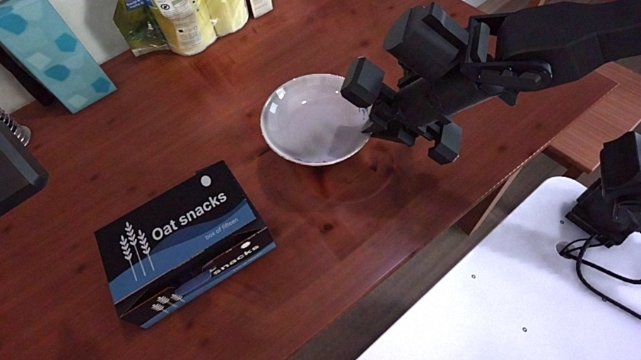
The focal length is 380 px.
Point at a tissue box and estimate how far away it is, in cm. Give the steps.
Location: (76, 83)
Edges: (54, 94), (100, 68)
Span in pixels = √((100 − 54)² + (94 − 68)²) = 53 px
True span ≈ 11.0 cm
Depth = focal length × true span / span in pixels = 380 × 11.0 / 53 = 78.9 cm
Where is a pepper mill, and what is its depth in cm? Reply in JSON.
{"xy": [27, 79], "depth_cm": 83.0}
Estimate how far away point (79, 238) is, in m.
0.676
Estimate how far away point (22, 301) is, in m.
0.626
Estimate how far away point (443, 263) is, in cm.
123.8
